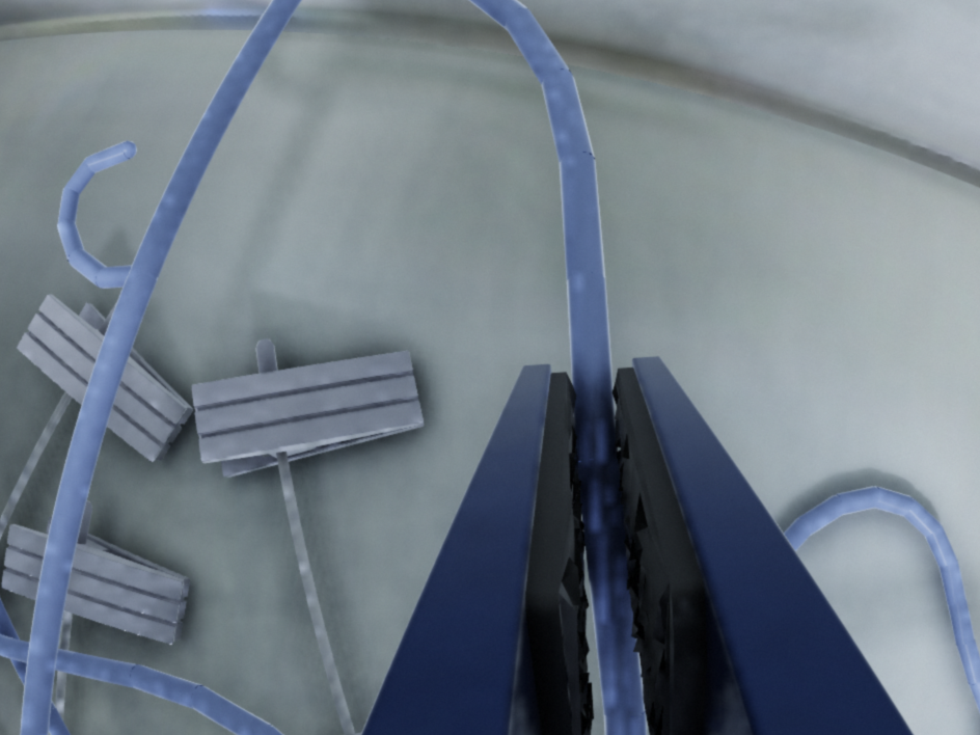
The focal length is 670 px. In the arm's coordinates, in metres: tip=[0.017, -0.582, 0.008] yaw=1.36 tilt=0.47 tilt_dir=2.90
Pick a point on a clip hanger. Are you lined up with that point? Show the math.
Clip hanger: at (52, 347)
Spot straight below the gripper: (592, 480)
Offset right in the picture ≈ -0.142 m
Offset up in the picture ≈ 0.041 m
Picture right, in the arm's axes = (cos(yaw), sin(yaw)) = (cos(1.36), sin(1.36)) = (0.209, 0.978)
Picture up, in the arm's axes = (-sin(yaw), cos(yaw)) = (-0.978, 0.209)
Move = offset right * picture right + offset up * picture up = -0.142 * (0.209, 0.978) + 0.041 * (-0.978, 0.209) = (-0.070, -0.130) m
New position = tip + move = (0.017, -0.582) + (-0.070, -0.130) = (-0.053, -0.712) m
Length of the move = sqrt((-0.070)^2 + (-0.130)^2) = 0.148 m
Lined up (within 0.02 m)? 0.148 >= 0.02, so no
